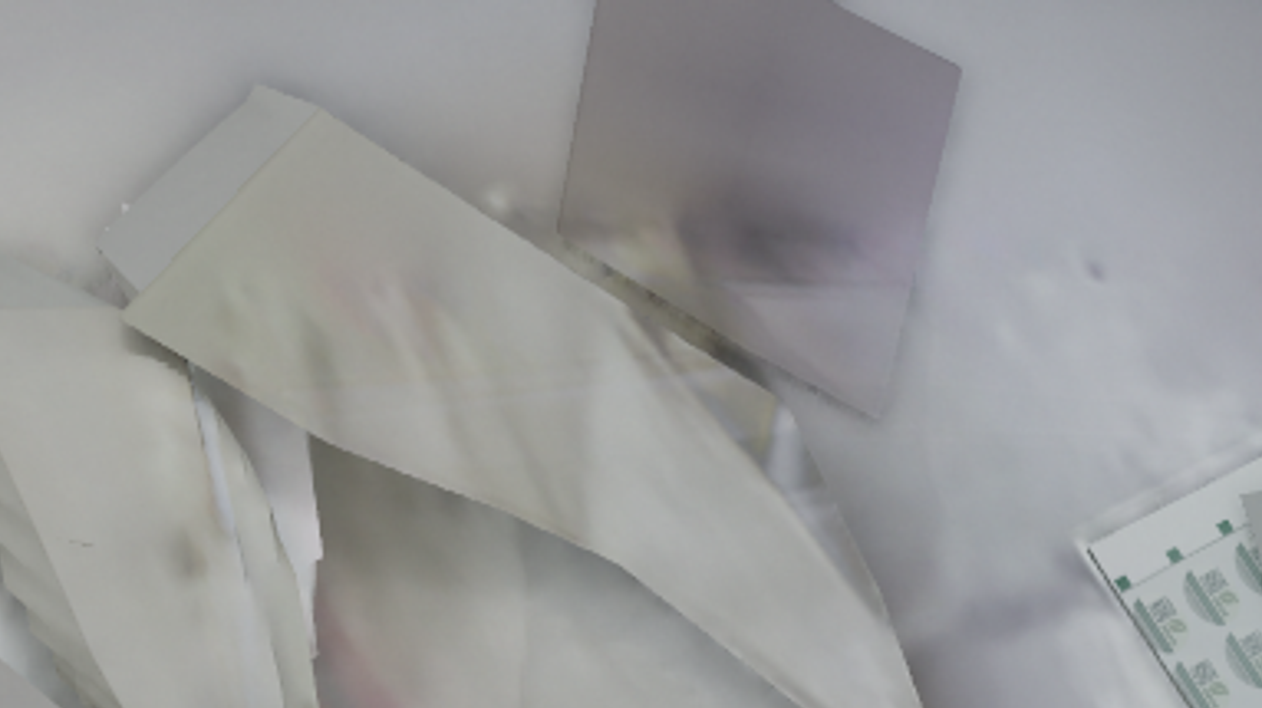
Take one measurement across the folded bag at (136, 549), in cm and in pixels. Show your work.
Physical span ≈ 8.4 cm
Edges: (24, 605), (261, 487)
Span in the image = √((261 - 24)² + (605 - 487)²) = 265 px
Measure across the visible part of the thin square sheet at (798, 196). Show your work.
Physical span ≈ 12.5 cm
Edges: (570, 142), (925, 226)
Span in the image = √((925 - 570)² + (226 - 142)²) = 365 px
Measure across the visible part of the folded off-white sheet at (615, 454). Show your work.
Physical span ≈ 28.5 cm
Edges: (161, 177), (892, 624)
Span in the image = √((892 - 161)² + (624 - 177)²) = 857 px
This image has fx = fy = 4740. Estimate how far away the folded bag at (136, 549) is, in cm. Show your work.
Distance = focal length · physical span / span in the image = 4740 · 8.4 / 265 = 150.2 cm
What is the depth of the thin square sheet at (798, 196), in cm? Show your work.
Distance = focal length · physical span / span in the image = 4740 · 12.5 / 365 = 162.3 cm
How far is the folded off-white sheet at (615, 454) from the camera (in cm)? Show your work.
Distance = focal length · physical span / span in the image = 4740 · 28.5 / 857 = 157.6 cm
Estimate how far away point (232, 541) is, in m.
1.51
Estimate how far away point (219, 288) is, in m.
1.54
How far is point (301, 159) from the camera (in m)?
1.57
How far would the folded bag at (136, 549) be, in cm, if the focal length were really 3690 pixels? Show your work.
Distance = focal length · physical span / span in the image = 3690 · 8.4 / 265 = 117.0 cm
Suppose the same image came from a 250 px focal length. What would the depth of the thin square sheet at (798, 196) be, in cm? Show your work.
Distance = focal length · physical span / span in the image = 250 · 12.5 / 365 = 8.6 cm
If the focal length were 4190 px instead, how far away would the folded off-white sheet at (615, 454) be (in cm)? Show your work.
Distance = focal length · physical span / span in the image = 4190 · 28.5 / 857 = 139.3 cm
